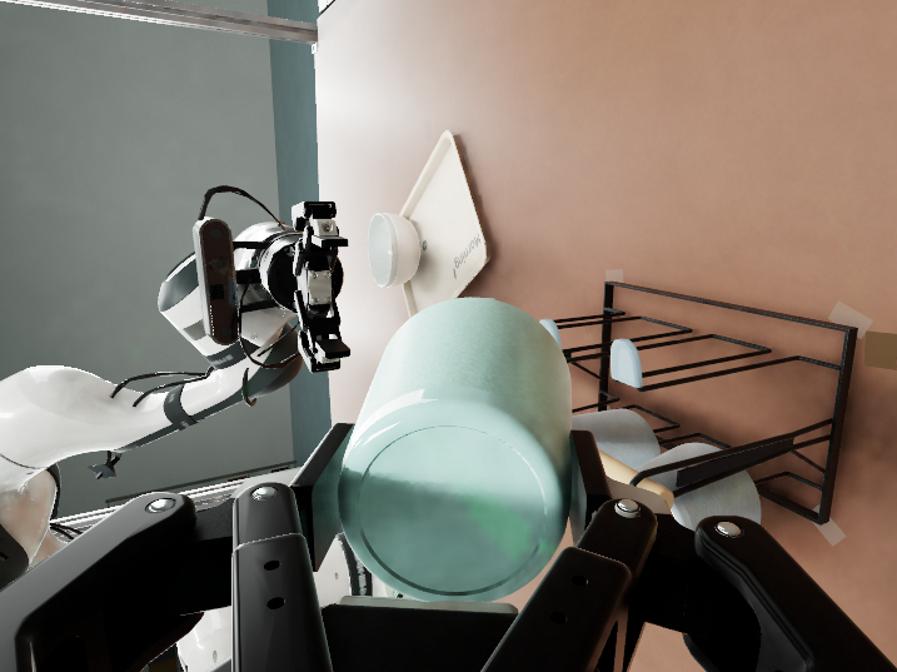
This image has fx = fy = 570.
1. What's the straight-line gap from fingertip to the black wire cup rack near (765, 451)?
24.0 centimeters
